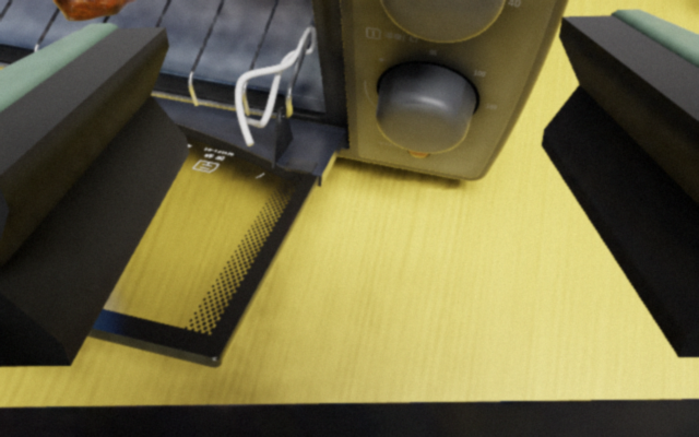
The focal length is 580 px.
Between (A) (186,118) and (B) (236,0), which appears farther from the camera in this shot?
(B) (236,0)

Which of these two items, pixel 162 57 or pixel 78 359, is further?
pixel 78 359

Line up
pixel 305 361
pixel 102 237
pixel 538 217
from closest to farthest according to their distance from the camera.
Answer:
pixel 102 237
pixel 305 361
pixel 538 217

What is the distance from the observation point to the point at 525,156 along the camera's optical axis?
11.84 inches

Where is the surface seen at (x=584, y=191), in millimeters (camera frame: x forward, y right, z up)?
(80, 32, 4)

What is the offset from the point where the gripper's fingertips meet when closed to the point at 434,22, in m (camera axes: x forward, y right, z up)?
(0.062, 0.021, 0.030)

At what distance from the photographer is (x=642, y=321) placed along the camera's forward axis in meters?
0.26

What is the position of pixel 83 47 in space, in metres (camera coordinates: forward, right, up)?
(0.079, -0.036, 0.023)

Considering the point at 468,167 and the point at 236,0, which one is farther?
the point at 236,0

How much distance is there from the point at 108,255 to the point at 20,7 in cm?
30.5

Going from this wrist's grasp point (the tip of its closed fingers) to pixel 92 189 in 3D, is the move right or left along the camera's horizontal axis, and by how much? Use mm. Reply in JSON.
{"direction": "left", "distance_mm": 34}

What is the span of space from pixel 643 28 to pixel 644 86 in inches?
0.84

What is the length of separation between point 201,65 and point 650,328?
0.24m

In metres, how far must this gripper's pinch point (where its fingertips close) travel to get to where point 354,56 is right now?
0.12

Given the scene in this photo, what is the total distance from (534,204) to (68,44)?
0.25 meters

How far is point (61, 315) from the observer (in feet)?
0.19

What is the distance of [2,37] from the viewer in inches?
11.54

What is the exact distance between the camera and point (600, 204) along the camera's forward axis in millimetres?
75

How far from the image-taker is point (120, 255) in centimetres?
7.1

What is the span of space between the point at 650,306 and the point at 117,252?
6.1 centimetres

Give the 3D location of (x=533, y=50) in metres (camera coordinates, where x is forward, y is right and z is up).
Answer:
(0.187, 0.059, 0.054)

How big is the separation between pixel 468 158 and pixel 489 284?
6.1cm

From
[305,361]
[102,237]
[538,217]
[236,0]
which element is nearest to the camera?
[102,237]

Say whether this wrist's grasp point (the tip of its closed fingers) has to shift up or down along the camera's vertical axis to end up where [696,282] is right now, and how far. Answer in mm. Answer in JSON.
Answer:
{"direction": "down", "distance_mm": 31}

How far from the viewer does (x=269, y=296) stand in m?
0.27

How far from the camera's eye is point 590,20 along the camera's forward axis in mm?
85

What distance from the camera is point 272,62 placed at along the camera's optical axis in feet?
0.93
